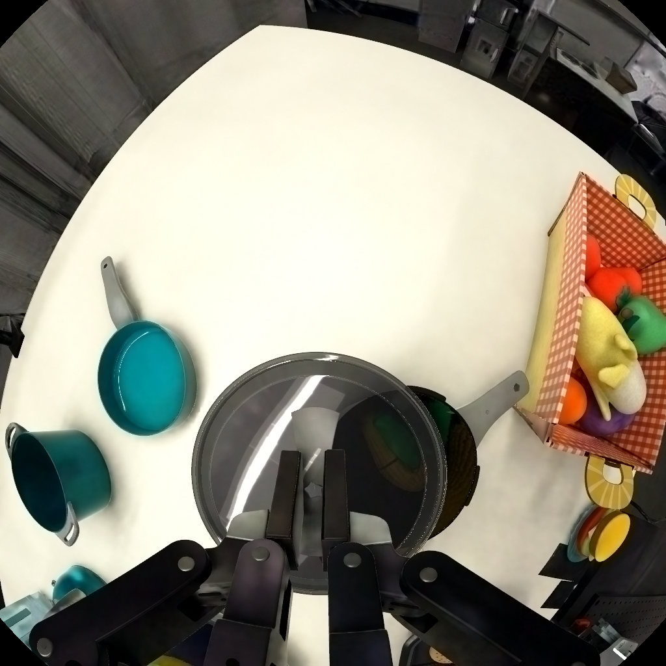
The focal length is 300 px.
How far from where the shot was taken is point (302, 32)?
1.205 feet

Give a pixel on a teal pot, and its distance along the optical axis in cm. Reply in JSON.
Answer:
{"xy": [47, 475], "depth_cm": 23.0}

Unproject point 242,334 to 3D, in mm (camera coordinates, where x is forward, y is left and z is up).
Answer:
(281, 86, -2)

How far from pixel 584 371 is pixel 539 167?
0.964 feet

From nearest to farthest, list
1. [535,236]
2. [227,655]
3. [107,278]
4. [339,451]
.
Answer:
[227,655], [339,451], [107,278], [535,236]

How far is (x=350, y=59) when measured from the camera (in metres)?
0.35

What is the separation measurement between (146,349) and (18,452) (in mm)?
222

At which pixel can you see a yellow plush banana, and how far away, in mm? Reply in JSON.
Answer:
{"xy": [616, 373], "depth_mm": 161}

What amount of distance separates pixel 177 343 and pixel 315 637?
372 millimetres

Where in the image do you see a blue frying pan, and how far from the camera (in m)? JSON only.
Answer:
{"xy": [155, 389], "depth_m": 0.271}

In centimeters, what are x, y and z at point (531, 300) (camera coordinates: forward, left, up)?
(28.1, -21.7, 3.5)

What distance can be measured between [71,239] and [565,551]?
79.7 centimetres

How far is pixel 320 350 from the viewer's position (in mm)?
277

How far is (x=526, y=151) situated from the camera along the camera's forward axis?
31.4cm

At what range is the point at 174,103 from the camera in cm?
34.1

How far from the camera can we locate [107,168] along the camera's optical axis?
0.32 metres

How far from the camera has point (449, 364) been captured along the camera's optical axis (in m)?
0.27

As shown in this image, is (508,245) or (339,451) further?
(508,245)

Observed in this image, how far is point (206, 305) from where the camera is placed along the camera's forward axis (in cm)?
28.6

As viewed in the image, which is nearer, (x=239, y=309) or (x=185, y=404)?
(x=185, y=404)
